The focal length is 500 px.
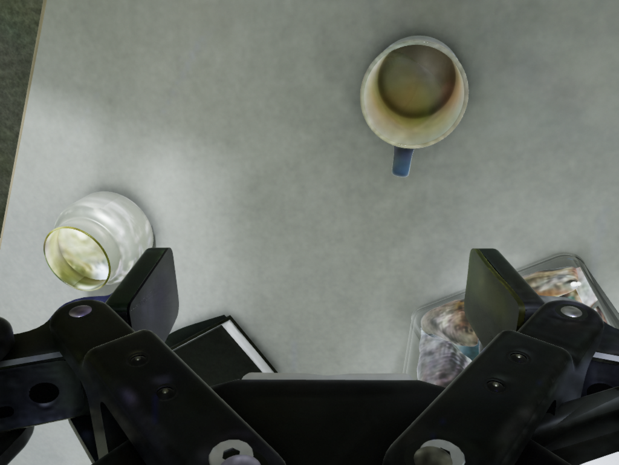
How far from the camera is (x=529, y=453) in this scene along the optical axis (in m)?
0.070

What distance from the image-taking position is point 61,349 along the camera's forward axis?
0.095 meters

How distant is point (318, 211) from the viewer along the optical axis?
41.1cm

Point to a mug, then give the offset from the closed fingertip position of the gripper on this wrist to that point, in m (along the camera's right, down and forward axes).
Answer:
(405, 77), offset (0.062, -0.114, 0.183)

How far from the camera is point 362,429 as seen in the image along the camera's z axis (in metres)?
0.075

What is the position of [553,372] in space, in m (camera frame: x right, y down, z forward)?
(0.037, 0.021, 0.077)

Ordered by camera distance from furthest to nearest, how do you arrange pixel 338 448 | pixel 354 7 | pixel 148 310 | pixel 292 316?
pixel 292 316 → pixel 354 7 → pixel 148 310 → pixel 338 448

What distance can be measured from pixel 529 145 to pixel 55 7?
36.6 cm

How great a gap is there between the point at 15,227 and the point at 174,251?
0.166 metres

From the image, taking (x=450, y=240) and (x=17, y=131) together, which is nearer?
(x=450, y=240)

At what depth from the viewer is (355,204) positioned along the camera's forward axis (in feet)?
1.316

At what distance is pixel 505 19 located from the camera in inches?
12.71

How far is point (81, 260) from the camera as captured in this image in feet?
1.418

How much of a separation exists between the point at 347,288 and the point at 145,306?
0.325 m

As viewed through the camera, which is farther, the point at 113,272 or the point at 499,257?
the point at 113,272

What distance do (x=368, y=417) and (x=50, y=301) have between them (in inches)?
20.75

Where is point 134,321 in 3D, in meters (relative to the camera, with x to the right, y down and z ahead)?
(-0.040, 0.020, 0.114)

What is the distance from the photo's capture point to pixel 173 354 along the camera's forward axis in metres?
0.081

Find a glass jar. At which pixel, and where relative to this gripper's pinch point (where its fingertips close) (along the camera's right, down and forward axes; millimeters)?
(86, 238), offset (-190, -3, 260)
